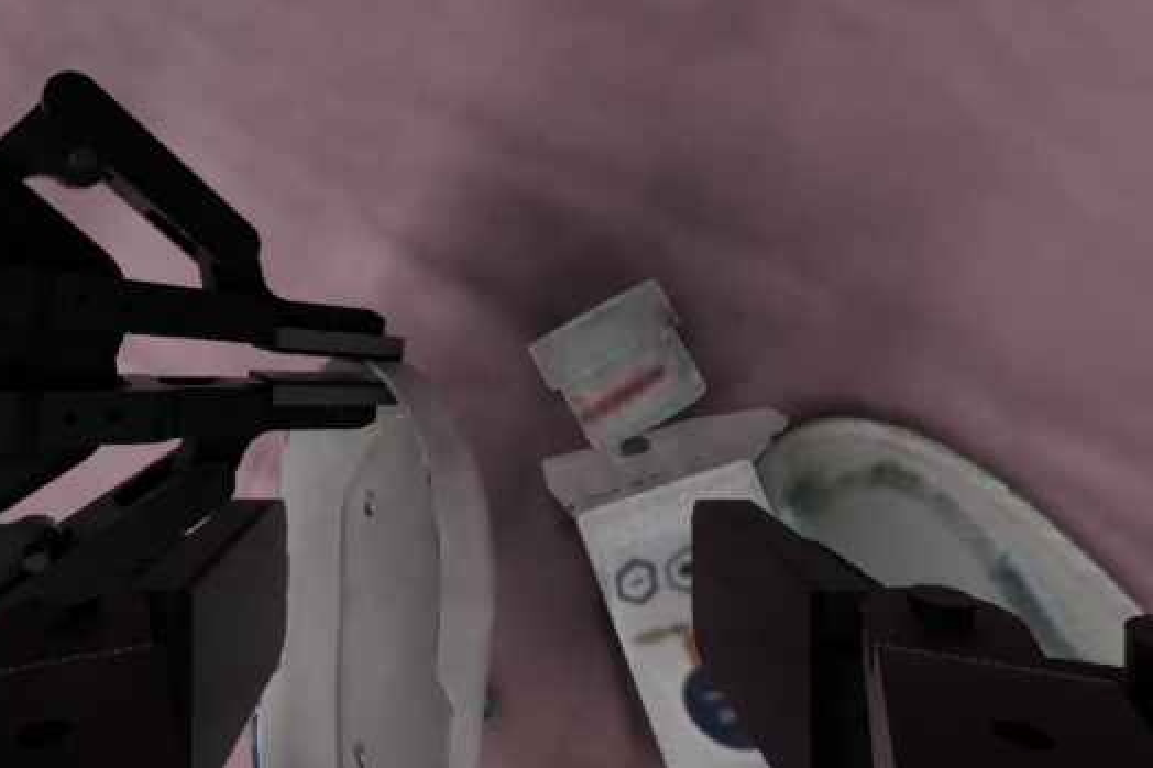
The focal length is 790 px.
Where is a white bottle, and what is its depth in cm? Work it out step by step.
Pixel: (606, 412)
Opposite edges: (578, 422), (692, 360)
Size in pixels = sqrt((692 - 578)^2 + (422 - 360)^2) = 130 px
Actual size: about 4.7 cm
Distance from the camera = focal length * actual size / size in pixels = 790 * 4.7 / 130 = 28.6 cm
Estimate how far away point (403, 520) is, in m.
0.233
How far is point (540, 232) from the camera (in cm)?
34.8
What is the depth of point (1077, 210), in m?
0.286
